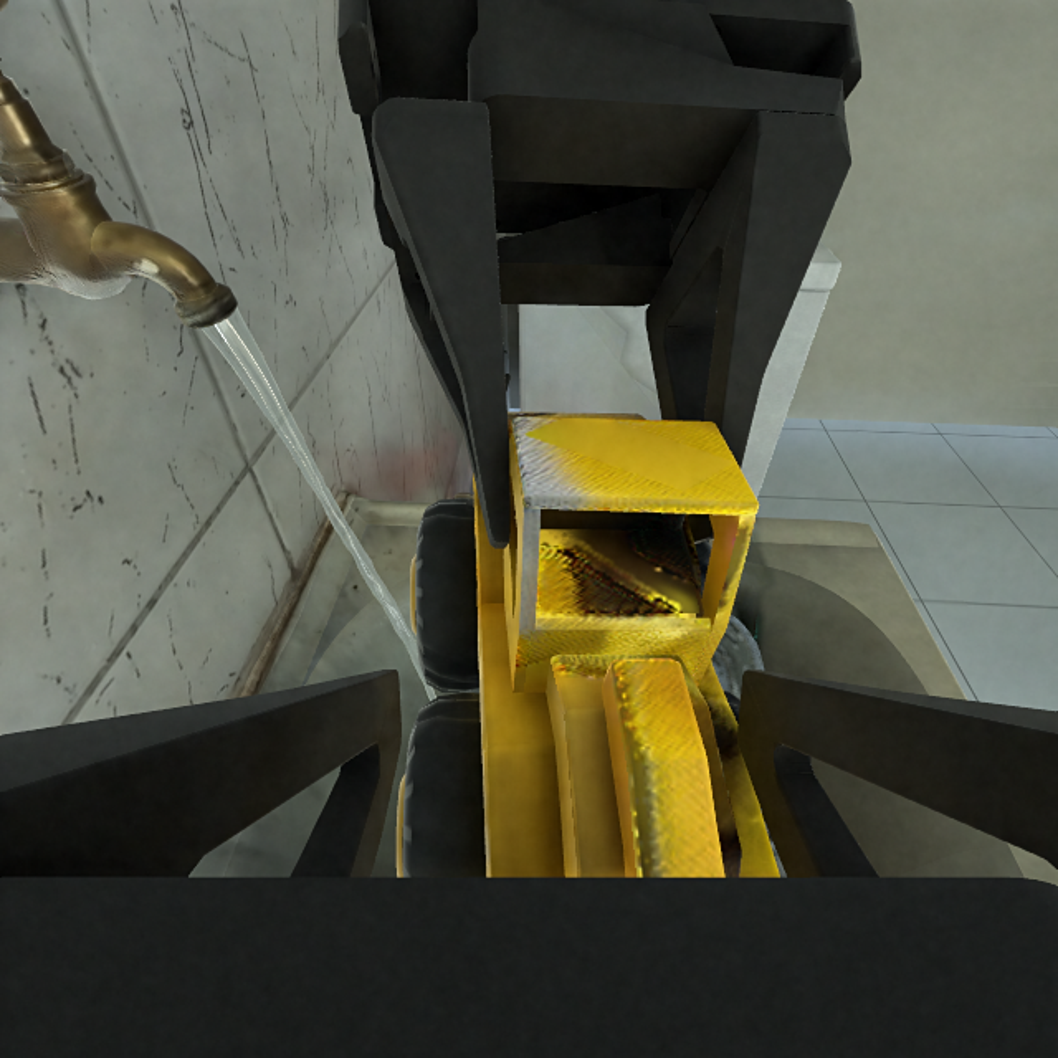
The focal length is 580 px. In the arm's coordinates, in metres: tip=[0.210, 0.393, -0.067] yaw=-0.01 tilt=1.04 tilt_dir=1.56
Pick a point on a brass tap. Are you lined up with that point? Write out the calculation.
Brass tap: pixel (66, 210)
Where the gripper would land, going straight down: (567, 726)
Offset right in the picture ≈ -0.158 m
Offset up in the picture ≈ 0.152 m
Picture right, in the arm's axes = (cos(yaw), sin(yaw)) = (cos(-0.01), sin(-0.01)) = (1.000, -0.010)
Picture up, in the arm's axes = (-sin(yaw), cos(yaw)) = (0.010, 1.000)
Move = offset right × picture right + offset up × picture up = -0.158 × (1.000, -0.010) + 0.152 × (0.010, 1.000) = (-0.156, 0.154) m
Target = tip + move = (0.210, 0.393) + (-0.156, 0.154) = (0.054, 0.547) m
Length of the move = √((-0.156)² + 0.154²) = 0.219 m
Lined up (within 0.02 m)? 0.219 ≥ 0.02, so no
